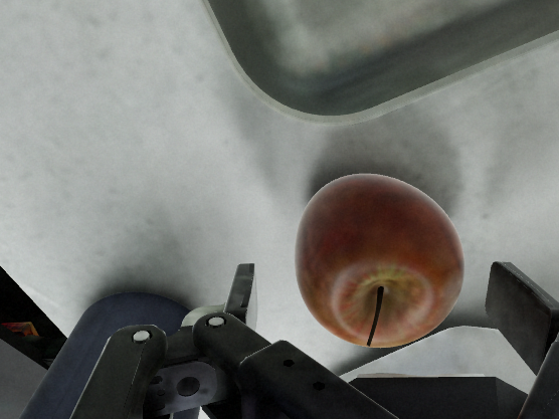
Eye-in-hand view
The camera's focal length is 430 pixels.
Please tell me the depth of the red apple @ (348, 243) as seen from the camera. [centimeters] about 14.1 cm
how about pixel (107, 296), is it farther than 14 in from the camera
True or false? false
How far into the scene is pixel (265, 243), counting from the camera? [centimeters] about 20.3 cm
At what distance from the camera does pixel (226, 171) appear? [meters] about 0.186 m
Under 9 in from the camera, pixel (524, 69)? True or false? true
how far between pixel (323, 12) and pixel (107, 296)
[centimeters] about 22.6 cm
